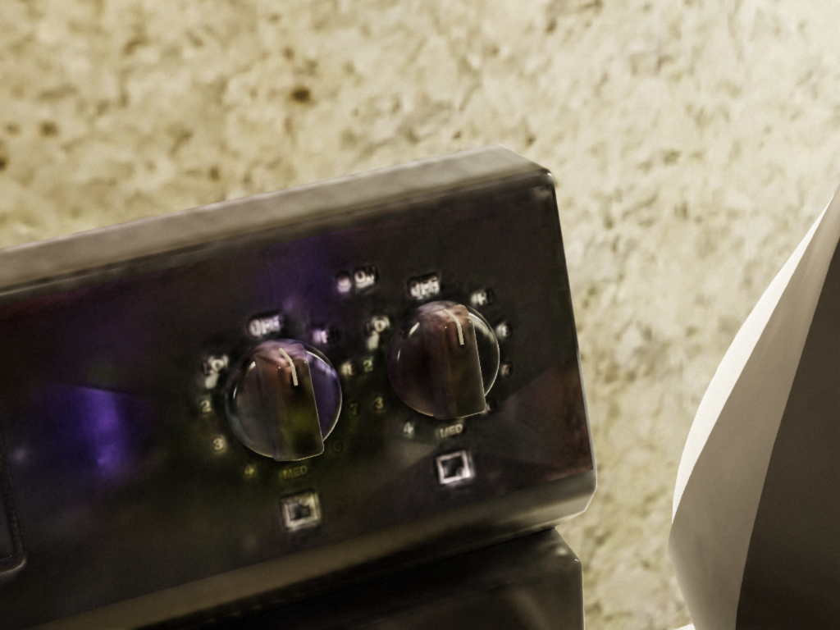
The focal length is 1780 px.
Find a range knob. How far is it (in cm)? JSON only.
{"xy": [437, 349], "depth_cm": 75.7}
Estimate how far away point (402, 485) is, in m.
0.79
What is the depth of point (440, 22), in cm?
83.4
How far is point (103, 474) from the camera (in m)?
0.74
